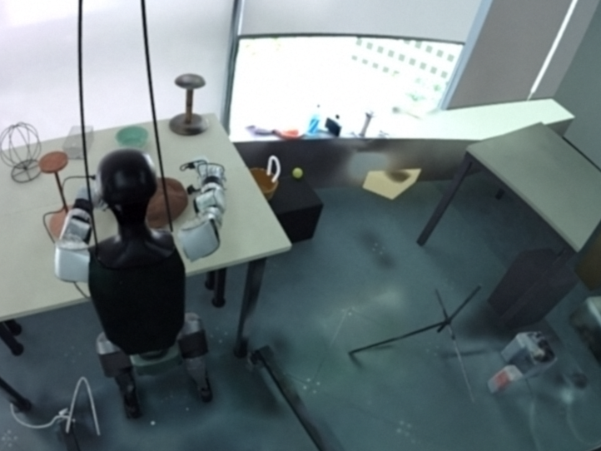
Is distance camera to the point at (146, 322) smaller than 4 feet? (Y/N) Answer: Y
I'd like to know the distance between the point at (146, 322) and the point at (505, 292). Answer: 6.8 feet
Tell me how far into the scene the dark hat stand at (200, 126) sits, measured from the camera. Answer: 5.1 feet
What's the camera's distance to the point at (307, 214)? Answer: 6.9 feet
Could you figure out which of the point at (548, 218) and the brown wooden hat stand at (54, 161) is farther away? Answer: The point at (548, 218)
I want to know how far the point at (126, 411) is from the camera. Answer: 4.6 feet
